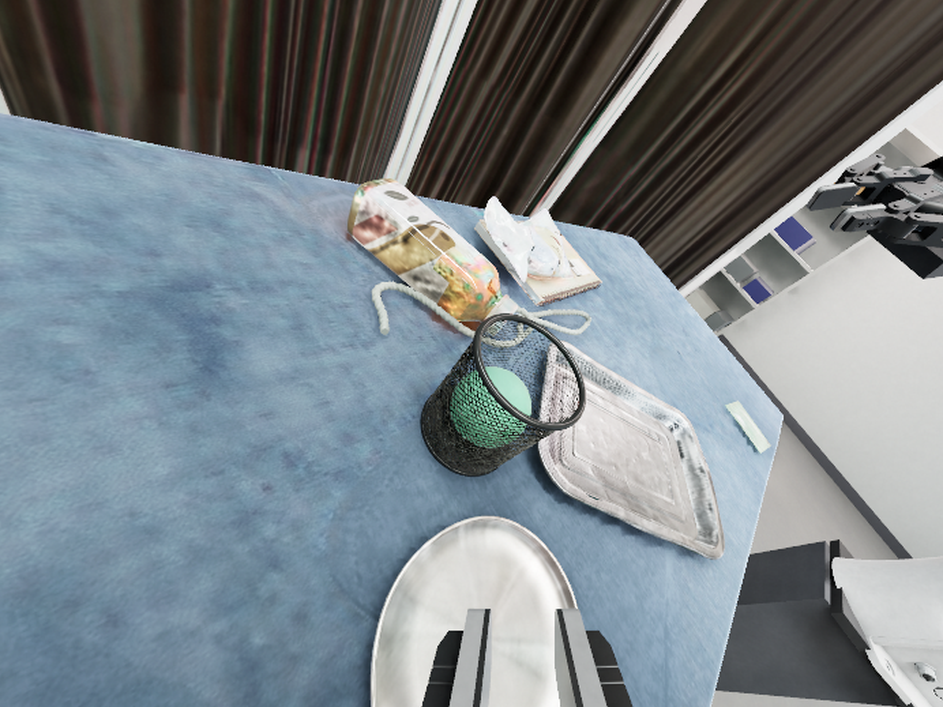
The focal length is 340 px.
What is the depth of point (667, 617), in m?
0.29
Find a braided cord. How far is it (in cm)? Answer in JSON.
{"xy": [416, 296], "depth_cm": 32.3}
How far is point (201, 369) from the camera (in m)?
0.20
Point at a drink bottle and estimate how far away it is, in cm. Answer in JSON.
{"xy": [398, 243], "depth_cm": 30.5}
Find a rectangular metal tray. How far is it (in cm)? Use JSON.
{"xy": [649, 482], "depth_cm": 37.9}
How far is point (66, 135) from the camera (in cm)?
23.3
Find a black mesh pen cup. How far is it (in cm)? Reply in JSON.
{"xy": [489, 463], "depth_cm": 24.4}
